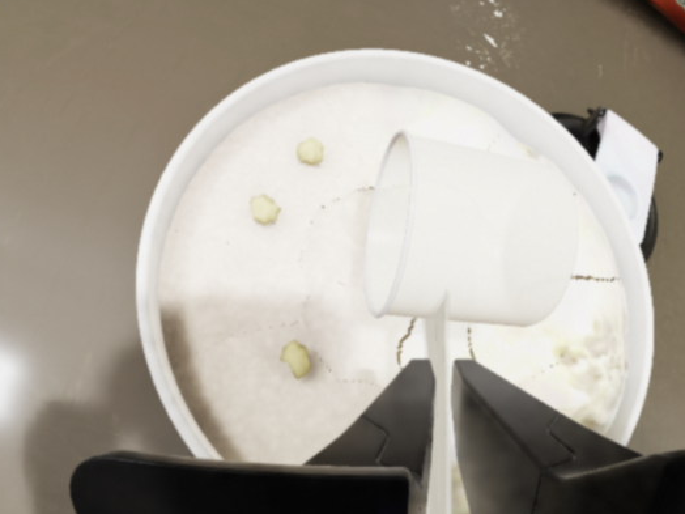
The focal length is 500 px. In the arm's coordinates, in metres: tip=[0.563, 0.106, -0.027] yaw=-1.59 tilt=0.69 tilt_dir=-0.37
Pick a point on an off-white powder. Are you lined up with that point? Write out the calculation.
Off-white powder: at (208, 302)
Spot straight below the gripper: (389, 398)
Offset right in the image ~ -0.053 m
Offset up in the image ~ 0.023 m
Image right, in the arm's axes = (cos(yaw), sin(yaw)) = (cos(-1.59), sin(-1.59)) = (-0.019, -1.000)
Image up, in the arm's axes = (-sin(yaw), cos(yaw)) = (1.000, -0.019)
Move = offset right * image right + offset up * image up = -0.053 * (-0.019, -1.000) + 0.023 * (1.000, -0.019) = (0.024, 0.053) m
Target = tip + move = (0.563, 0.106) + (0.024, 0.053) = (0.587, 0.159) m
Distance to move = sqrt(0.024**2 + 0.053**2) = 0.058 m
Lined up (within 0.02 m)? 0.058 >= 0.02, so no
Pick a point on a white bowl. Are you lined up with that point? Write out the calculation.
White bowl: at (208, 139)
Spot straight below the gripper: (389, 398)
Offset right in the image ~ -0.060 m
Offset up in the image ~ 0.072 m
Image right, in the arm's axes = (cos(yaw), sin(yaw)) = (cos(-1.59), sin(-1.59)) = (-0.019, -1.000)
Image up, in the arm's axes = (-sin(yaw), cos(yaw)) = (1.000, -0.019)
Move = offset right * image right + offset up * image up = -0.060 * (-0.019, -1.000) + 0.072 * (1.000, -0.019) = (0.073, 0.059) m
Target = tip + move = (0.563, 0.106) + (0.073, 0.059) = (0.636, 0.165) m
Distance to move = sqrt(0.073**2 + 0.059**2) = 0.094 m
Lined up (within 0.02 m)? 0.094 >= 0.02, so no
